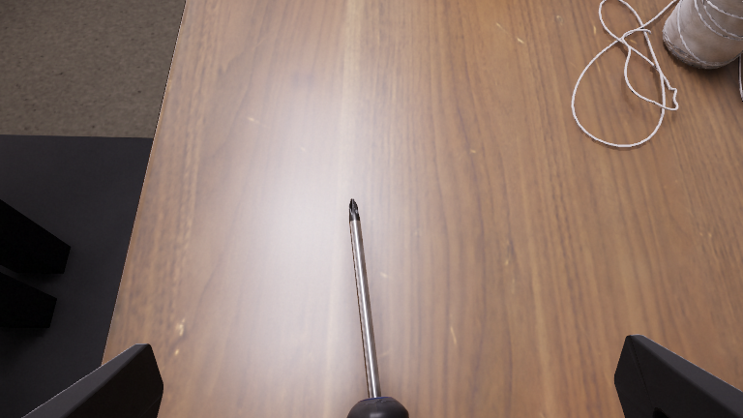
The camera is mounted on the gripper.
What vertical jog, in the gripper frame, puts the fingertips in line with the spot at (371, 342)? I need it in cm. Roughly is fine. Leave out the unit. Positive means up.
-9
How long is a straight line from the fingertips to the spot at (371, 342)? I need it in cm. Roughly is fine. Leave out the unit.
13
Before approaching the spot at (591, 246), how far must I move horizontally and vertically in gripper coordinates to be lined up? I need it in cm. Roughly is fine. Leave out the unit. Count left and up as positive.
[-12, -7]
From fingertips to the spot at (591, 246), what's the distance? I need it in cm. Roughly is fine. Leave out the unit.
21
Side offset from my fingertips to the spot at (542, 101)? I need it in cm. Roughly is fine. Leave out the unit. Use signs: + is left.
-10
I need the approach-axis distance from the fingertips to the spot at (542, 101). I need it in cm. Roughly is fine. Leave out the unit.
23
